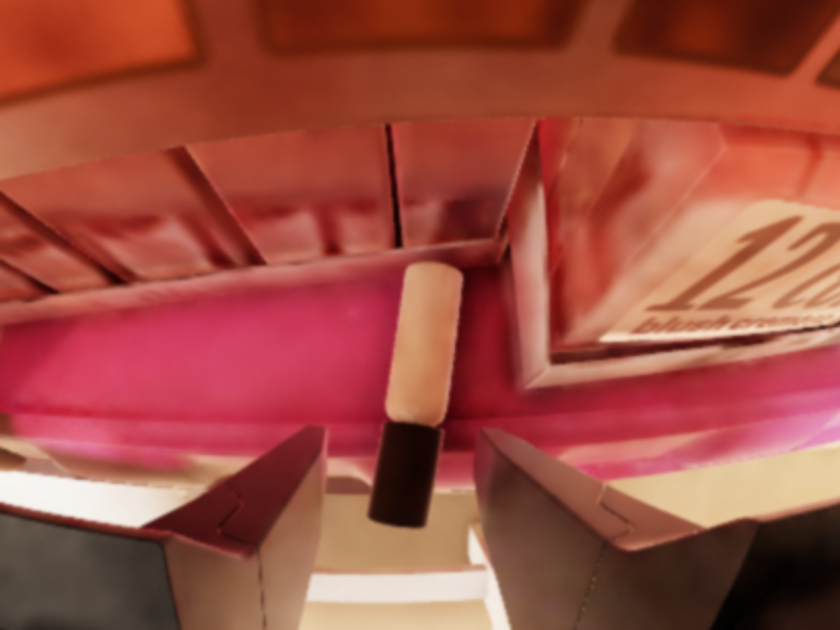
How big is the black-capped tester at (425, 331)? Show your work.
True size ≈ 3.8 cm
Edges: (413, 421), (436, 263)
Size in pixels = √((436 - 413)² + (421 - 263)²) = 160 px
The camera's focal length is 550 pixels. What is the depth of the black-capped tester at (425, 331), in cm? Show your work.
Depth = focal length · true size / size in pixels = 550 · 3.8 / 160 = 13.1 cm
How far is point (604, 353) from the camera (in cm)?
13.1
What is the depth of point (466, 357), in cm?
13.7
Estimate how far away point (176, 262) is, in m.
0.135
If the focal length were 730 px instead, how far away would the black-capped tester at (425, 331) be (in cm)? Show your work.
Depth = focal length · true size / size in pixels = 730 · 3.8 / 160 = 17.3 cm
